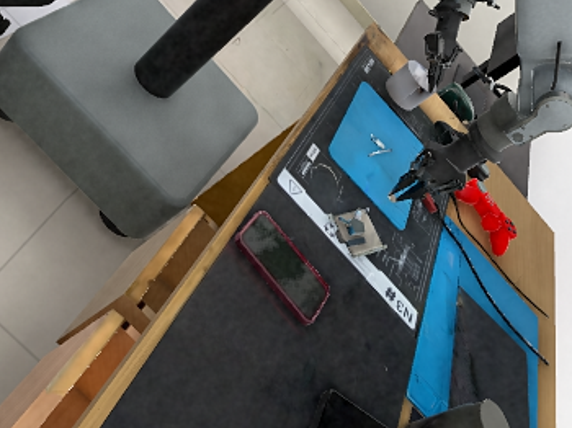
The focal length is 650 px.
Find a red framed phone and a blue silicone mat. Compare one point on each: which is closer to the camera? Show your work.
Red framed phone: pixel (304, 303), depth ≈ 85.5 cm
Blue silicone mat: pixel (445, 291), depth ≈ 114.1 cm
Comparison: 85.5 < 114.1
Answer: red framed phone
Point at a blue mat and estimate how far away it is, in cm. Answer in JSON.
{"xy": [350, 160], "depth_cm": 114.3}
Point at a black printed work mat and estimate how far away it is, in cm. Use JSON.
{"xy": [316, 195], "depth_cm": 102.1}
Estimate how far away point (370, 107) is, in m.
1.305
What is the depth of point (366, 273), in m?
1.007
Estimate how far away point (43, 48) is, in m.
1.553
